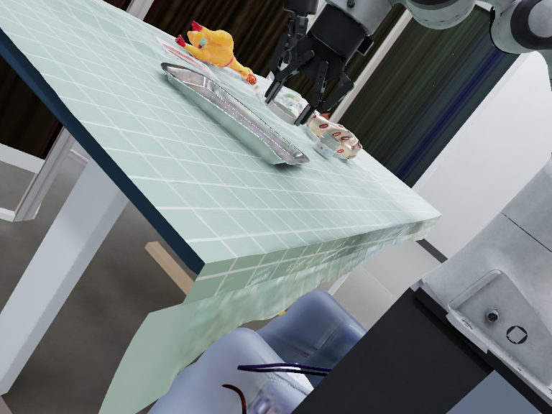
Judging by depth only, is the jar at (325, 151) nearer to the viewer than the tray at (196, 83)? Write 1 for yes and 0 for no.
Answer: 0
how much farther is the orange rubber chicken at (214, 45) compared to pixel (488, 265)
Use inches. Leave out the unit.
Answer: 18.4
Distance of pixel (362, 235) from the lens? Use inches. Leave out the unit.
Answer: 27.6
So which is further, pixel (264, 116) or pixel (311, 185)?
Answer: pixel (264, 116)
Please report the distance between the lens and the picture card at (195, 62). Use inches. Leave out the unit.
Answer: 38.5
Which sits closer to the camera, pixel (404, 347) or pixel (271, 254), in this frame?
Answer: pixel (271, 254)
